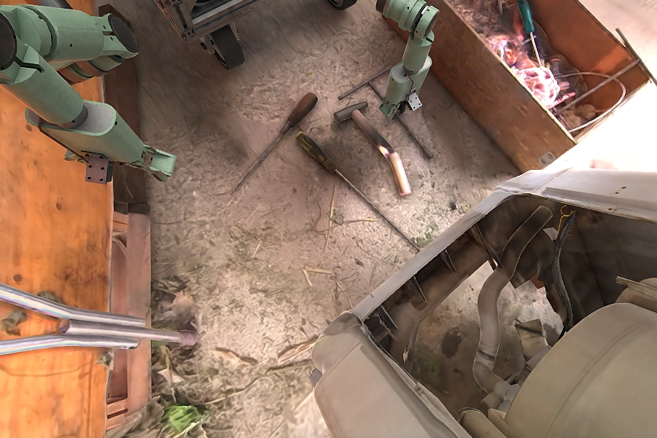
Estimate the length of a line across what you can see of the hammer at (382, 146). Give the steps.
Physical size: about 23.0 cm
Opposite edges: (347, 106), (406, 173)
Apparent size = sqrt((406 - 347)^2 + (173 - 106)^2) = 89 px
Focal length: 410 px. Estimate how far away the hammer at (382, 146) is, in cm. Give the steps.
Depth = focal length * physical size / apparent size = 410 * 23.0 / 89 = 106.0 cm
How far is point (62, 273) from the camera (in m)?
0.649
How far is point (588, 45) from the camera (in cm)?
101.1
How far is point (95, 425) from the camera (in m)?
0.673
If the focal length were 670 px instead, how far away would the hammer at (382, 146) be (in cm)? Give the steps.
Depth = focal length * physical size / apparent size = 670 * 23.0 / 89 = 173.1 cm
